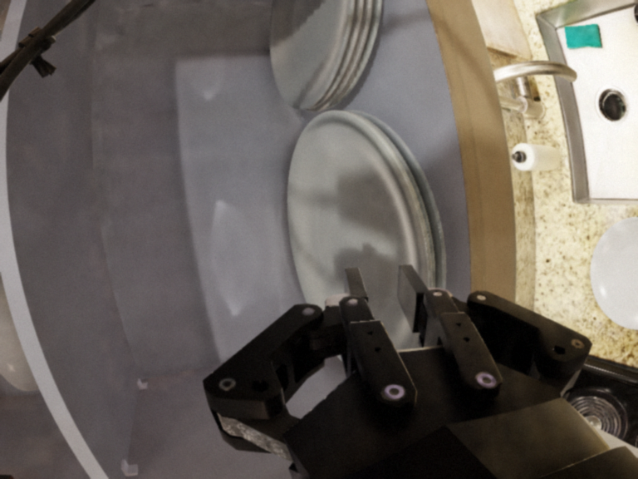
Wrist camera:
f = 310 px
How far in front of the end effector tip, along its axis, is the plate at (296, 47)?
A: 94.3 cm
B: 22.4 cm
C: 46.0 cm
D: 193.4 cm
B: 22.4 cm
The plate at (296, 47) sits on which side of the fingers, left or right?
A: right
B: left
B: left
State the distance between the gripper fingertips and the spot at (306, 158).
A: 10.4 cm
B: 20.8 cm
B: 20.8 cm
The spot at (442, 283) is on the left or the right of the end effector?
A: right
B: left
A: right
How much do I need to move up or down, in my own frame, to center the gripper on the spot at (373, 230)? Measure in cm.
0.3 cm up
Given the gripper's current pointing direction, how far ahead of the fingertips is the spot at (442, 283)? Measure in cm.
2.5 cm
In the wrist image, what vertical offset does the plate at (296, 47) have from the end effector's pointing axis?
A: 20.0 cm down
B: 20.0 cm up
B: 20.0 cm up
